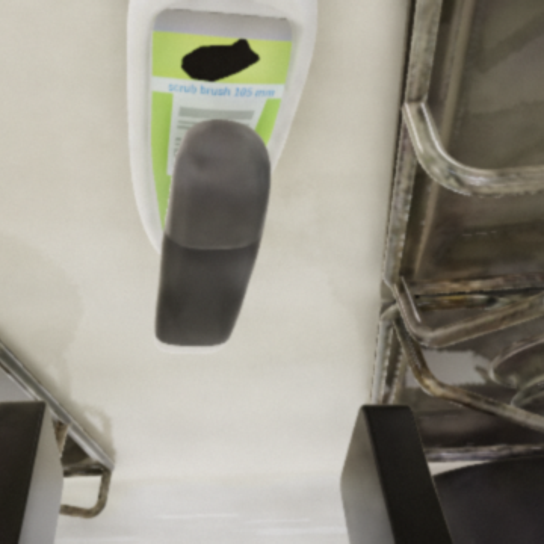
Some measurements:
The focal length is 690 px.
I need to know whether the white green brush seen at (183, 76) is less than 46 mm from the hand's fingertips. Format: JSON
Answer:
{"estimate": false}
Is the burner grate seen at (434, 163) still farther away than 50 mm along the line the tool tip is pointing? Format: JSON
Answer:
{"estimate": true}
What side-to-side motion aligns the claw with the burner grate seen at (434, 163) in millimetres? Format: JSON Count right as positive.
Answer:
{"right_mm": 60}
